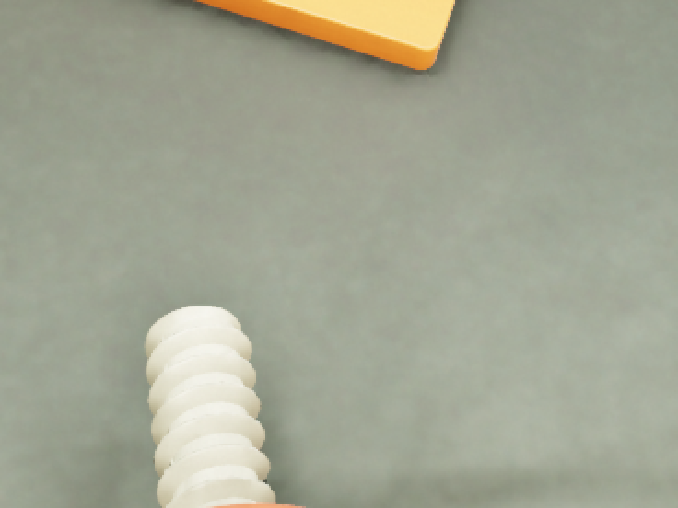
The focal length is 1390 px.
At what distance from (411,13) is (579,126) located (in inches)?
1.19

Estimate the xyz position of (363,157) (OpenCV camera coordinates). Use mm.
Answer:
(4, -14, 204)

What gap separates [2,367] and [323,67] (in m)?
0.07

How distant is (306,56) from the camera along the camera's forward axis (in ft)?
0.69

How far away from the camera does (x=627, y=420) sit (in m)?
0.19

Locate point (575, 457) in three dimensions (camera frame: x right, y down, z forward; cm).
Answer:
(3.2, 2.7, 18.8)

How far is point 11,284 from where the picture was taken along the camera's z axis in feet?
0.62

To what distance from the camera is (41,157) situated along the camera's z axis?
7.82 inches

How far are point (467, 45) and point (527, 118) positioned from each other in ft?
0.05

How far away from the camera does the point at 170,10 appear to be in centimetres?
21.2

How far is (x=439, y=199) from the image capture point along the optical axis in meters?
0.20

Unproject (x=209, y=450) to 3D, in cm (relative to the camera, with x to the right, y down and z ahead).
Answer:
(-1.4, 2.1, 14.7)

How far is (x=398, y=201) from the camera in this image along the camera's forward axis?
20.2 cm

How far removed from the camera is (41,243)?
193mm

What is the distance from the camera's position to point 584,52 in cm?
21.6

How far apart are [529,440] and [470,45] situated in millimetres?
63

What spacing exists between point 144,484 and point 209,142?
52 mm
